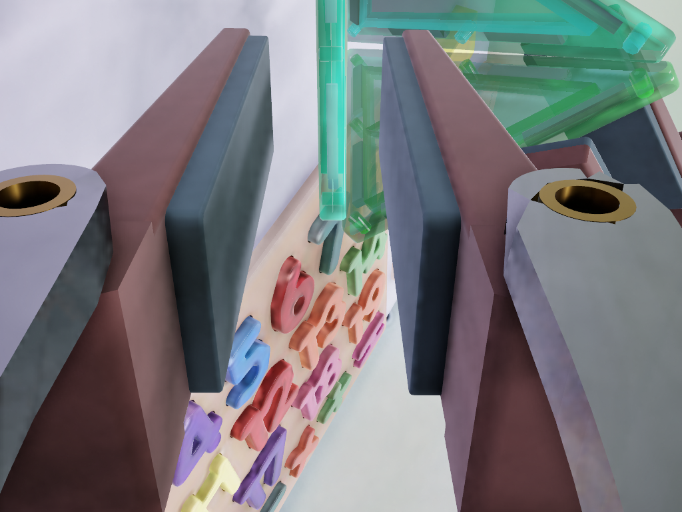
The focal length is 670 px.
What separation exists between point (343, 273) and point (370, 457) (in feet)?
0.593

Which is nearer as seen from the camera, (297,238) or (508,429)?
(508,429)

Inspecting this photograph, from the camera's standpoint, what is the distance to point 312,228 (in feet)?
0.948

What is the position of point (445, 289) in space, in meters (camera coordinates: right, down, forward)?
(0.009, 0.003, 0.057)

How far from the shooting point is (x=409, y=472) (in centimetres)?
46.8

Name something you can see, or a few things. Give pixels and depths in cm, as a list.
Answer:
- green tile [335, 120]: 14.4 cm
- pink number [324, 385]: 39.3 cm

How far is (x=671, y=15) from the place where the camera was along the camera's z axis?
0.396 metres

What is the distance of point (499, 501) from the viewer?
51 mm

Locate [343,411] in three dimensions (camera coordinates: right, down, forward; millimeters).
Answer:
(2, 115, 496)

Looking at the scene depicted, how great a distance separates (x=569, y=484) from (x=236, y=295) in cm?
3.8

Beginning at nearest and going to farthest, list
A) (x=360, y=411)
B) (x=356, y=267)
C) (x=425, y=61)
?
(x=425, y=61)
(x=356, y=267)
(x=360, y=411)

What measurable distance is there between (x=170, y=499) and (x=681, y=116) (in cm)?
39.8

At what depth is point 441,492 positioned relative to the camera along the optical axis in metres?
0.458

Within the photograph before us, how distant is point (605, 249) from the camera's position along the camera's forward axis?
38 millimetres

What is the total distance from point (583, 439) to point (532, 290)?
0.010 metres

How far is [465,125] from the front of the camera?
6.9 centimetres

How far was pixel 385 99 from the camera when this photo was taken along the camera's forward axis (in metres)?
0.097

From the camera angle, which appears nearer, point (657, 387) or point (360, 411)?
point (657, 387)
